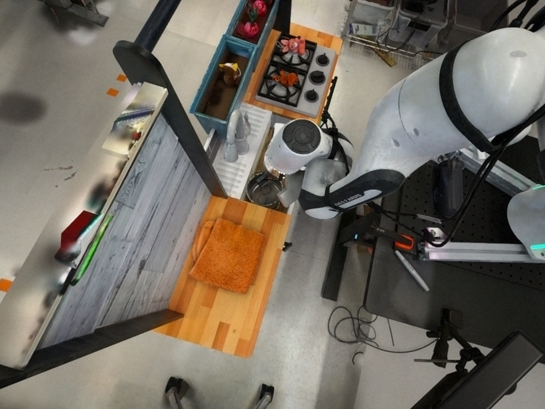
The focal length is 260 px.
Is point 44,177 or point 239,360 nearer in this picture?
point 239,360

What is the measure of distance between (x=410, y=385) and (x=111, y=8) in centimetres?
268.4

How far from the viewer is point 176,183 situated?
53.8cm

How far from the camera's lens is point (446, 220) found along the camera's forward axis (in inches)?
13.76

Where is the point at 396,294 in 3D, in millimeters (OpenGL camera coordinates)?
(290, -208, -593)

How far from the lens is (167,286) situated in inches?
26.08

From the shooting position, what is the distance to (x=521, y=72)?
0.210 m

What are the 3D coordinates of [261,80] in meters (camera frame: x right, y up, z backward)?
(-0.035, 0.422, -0.895)

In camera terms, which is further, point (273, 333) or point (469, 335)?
point (273, 333)

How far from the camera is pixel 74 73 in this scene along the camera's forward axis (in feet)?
5.103

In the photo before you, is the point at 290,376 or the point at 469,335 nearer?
the point at 469,335

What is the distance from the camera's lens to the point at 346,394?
3.816 feet

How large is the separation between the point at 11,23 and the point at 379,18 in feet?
7.130

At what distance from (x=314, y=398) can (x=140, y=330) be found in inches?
40.52

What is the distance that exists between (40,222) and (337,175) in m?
1.490

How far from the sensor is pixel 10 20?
163.6 cm

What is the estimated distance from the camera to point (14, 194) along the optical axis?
4.448 ft
